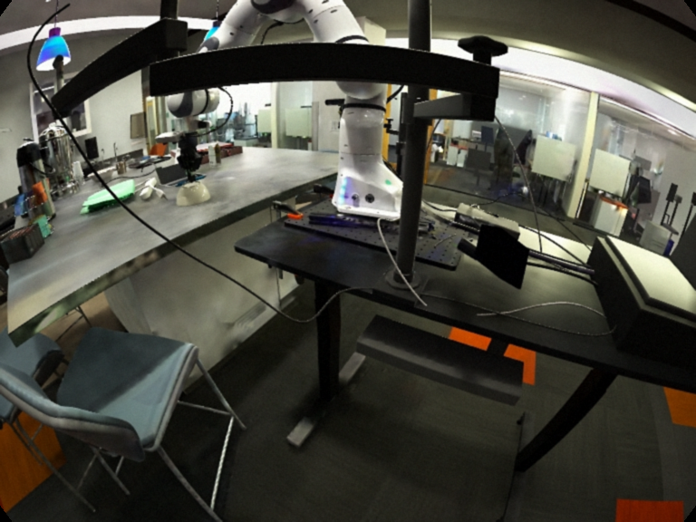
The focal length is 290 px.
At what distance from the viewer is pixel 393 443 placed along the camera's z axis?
113.9 cm

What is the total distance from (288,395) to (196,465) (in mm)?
592

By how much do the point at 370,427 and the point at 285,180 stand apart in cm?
116.6

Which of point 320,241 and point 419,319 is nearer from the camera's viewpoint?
point 320,241

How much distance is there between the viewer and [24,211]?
0.582 metres

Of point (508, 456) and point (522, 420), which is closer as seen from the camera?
point (508, 456)

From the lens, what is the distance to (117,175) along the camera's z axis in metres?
1.525

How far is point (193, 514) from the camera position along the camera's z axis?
2.453 ft

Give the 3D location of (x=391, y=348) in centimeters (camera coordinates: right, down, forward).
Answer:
(8.7, 17.4, 56.0)

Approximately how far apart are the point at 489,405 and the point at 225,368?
4.768 feet

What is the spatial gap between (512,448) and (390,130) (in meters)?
1.625

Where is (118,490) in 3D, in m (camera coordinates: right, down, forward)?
(-1.022, 1.022, 0.721)

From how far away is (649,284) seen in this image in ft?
1.128

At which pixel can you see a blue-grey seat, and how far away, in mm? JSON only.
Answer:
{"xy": [106, 401], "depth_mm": 584}

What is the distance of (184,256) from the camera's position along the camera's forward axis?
41.92 inches

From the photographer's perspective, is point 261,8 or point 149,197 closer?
point 261,8

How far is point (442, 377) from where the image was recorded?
50.9cm

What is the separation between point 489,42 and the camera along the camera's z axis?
0.481 feet

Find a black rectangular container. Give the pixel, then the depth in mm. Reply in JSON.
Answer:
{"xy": [28, 249], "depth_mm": 539}
